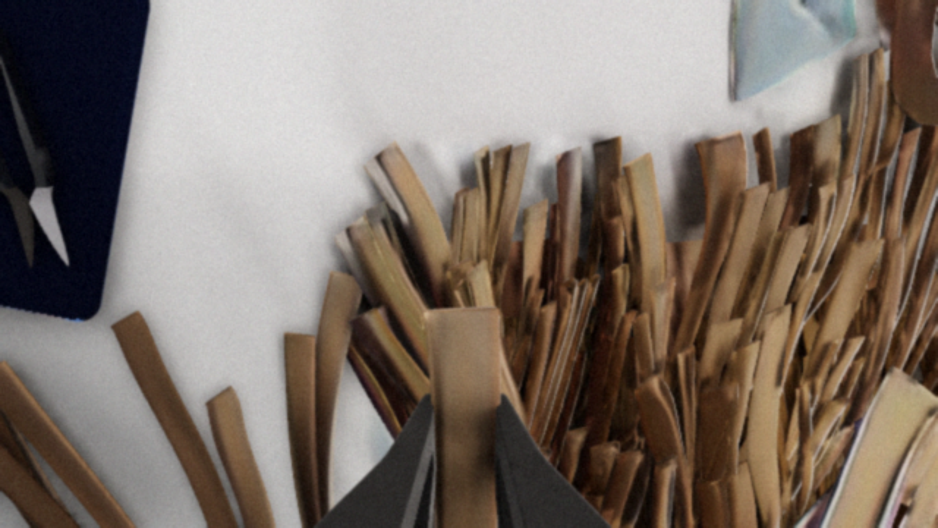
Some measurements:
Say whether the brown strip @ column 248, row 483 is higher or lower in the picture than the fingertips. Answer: In the picture, the brown strip @ column 248, row 483 appears lower than the fingertips.
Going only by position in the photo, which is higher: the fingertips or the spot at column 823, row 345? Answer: The spot at column 823, row 345 is higher in the photo.
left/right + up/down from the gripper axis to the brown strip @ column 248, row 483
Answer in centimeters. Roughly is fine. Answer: Go 14cm to the left and 17cm down.
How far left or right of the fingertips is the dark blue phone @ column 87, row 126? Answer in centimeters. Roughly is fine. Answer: Maybe 17cm to the left.
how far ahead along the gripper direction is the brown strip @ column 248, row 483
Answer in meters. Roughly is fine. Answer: 0.10m along the approach axis.
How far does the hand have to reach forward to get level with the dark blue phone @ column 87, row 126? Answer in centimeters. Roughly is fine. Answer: I'd say 12cm.
